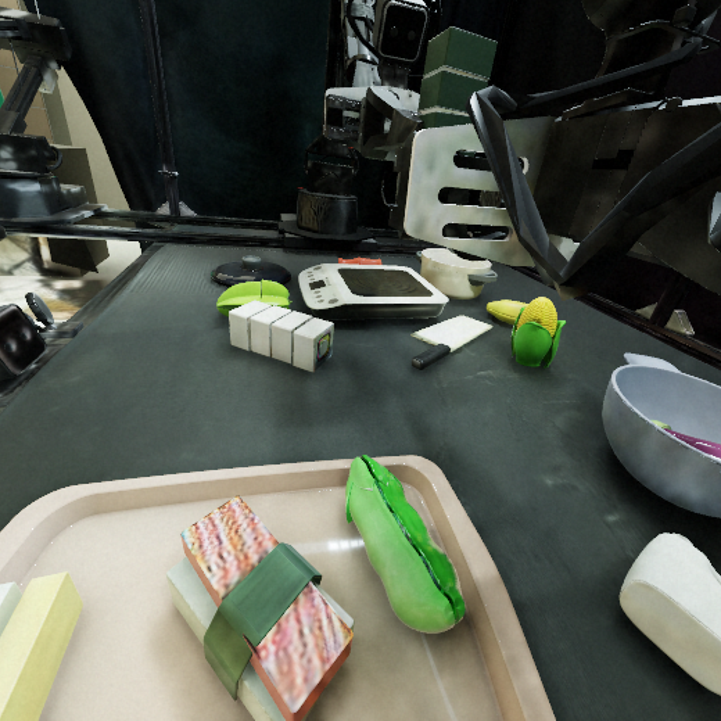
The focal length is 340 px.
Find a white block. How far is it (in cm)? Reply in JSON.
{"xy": [265, 336], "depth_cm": 31.5}
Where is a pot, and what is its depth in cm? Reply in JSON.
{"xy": [655, 397], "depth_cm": 28.6}
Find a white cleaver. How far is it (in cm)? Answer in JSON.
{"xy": [440, 333], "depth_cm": 41.4}
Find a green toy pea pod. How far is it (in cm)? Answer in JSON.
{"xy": [390, 565], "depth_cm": 14.7}
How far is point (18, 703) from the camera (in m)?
0.10
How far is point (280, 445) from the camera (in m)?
0.23
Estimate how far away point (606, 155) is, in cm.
12.3
